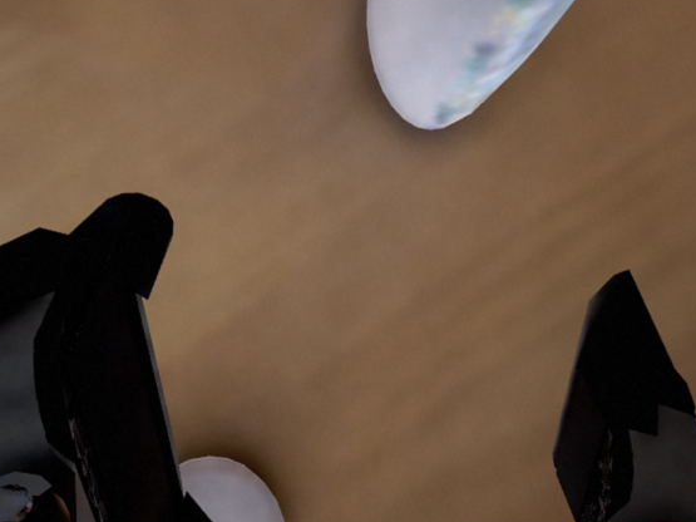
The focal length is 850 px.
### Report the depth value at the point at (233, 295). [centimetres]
~22.1 centimeters.

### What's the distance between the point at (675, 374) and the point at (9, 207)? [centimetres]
~16.8 centimeters.

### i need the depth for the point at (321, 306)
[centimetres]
~22.5 centimeters.

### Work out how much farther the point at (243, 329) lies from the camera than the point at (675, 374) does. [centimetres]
~11.0 centimeters.

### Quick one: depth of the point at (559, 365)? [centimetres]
~23.4 centimeters.

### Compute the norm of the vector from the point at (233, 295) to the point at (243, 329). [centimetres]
~0.9 centimeters.

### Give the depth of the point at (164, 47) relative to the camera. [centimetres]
~23.0 centimeters.

